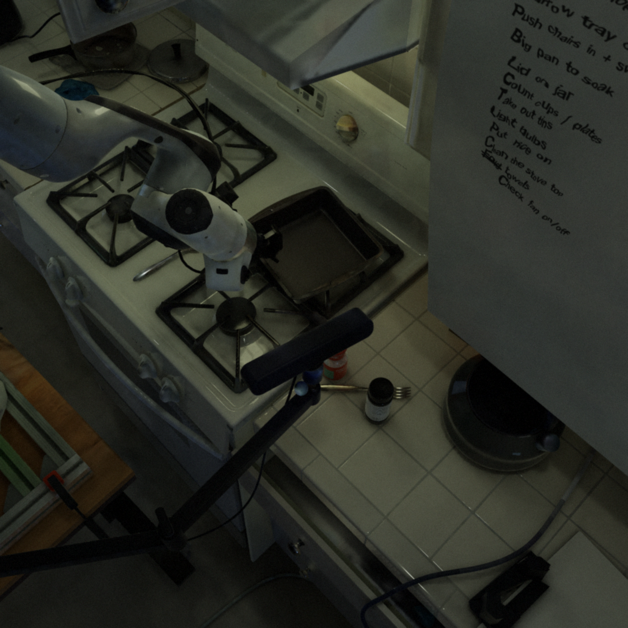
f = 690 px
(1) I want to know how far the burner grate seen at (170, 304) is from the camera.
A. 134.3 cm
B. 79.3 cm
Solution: A
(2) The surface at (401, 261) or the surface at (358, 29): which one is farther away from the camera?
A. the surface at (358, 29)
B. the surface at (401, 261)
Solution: B
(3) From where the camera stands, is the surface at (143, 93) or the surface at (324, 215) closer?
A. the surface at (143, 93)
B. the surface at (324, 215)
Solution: B
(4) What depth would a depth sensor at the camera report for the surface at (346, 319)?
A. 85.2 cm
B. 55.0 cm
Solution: A
